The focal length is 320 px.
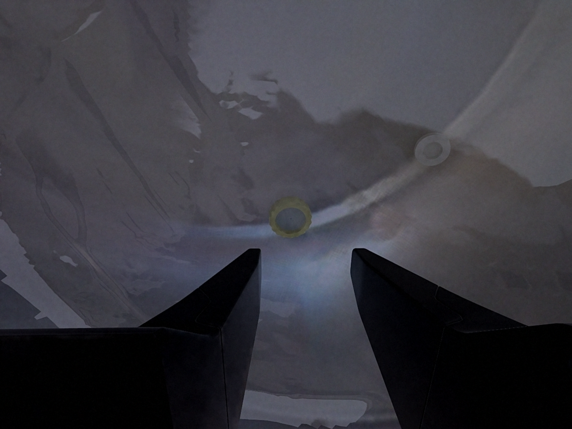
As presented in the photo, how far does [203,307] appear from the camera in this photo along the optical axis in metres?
0.065

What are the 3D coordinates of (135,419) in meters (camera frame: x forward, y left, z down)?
(0.038, 0.018, 0.025)

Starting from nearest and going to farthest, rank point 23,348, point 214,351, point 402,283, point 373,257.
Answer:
1. point 23,348
2. point 214,351
3. point 402,283
4. point 373,257

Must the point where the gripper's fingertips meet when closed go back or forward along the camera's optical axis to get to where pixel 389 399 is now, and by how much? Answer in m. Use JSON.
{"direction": "forward", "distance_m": 0.032}

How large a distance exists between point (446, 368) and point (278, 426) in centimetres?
11.6

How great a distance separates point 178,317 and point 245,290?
0.019 metres

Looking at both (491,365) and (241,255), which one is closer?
(491,365)

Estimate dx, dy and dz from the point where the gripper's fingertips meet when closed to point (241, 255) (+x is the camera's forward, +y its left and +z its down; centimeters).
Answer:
(-1.2, 2.1, -0.4)

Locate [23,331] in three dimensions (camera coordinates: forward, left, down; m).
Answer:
(0.034, 0.028, 0.013)

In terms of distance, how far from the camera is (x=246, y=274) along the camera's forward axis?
83 mm

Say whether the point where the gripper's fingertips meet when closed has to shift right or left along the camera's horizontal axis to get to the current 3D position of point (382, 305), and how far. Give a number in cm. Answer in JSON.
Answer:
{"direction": "right", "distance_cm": 1.8}

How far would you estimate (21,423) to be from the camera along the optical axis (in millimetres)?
38

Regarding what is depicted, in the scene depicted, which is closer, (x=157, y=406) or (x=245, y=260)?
(x=157, y=406)

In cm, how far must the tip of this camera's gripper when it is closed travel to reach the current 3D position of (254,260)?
2.4

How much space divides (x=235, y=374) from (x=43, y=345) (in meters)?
0.045

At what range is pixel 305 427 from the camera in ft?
0.474

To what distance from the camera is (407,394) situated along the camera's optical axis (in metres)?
0.072

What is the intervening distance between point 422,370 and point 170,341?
5.4cm

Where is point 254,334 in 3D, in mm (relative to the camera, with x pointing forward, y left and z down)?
(91, 9, 34)

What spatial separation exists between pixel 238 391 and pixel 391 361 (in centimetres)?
3.8

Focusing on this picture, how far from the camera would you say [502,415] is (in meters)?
0.046

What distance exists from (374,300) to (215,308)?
4.5cm

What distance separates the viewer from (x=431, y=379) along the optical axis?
6.3 cm

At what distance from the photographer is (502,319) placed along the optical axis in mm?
60

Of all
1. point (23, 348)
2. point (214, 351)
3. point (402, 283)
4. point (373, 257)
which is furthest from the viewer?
point (373, 257)

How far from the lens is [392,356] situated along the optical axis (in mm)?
79

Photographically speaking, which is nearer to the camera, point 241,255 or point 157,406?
point 157,406
